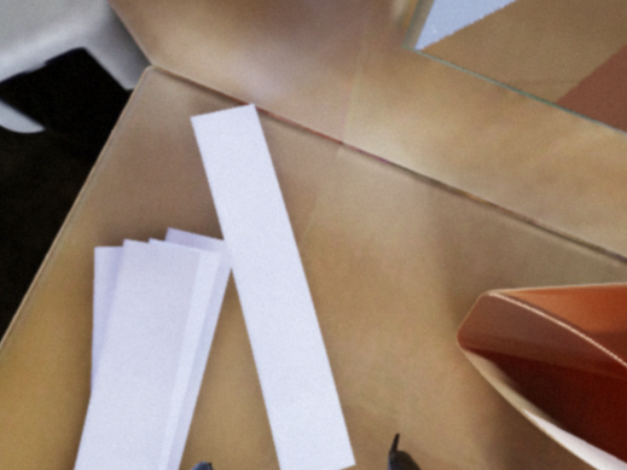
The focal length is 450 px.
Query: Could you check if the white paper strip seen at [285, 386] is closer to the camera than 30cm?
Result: Yes
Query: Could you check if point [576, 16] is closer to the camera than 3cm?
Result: No
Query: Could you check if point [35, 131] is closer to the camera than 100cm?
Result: Yes
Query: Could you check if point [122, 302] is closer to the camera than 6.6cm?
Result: No
